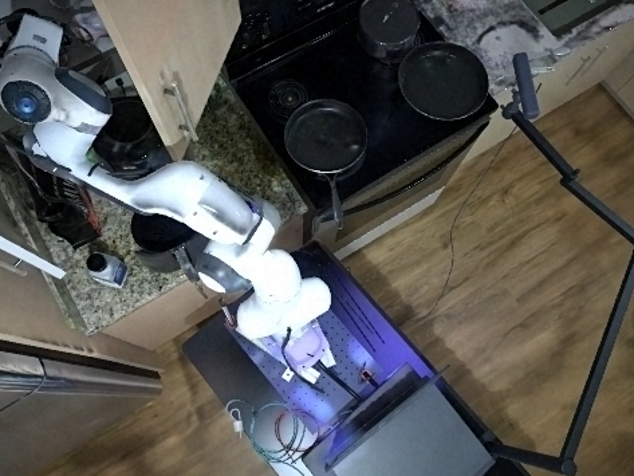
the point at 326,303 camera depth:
1.3 metres
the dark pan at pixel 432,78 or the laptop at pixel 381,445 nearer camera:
the laptop
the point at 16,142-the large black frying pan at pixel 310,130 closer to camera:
the point at 16,142
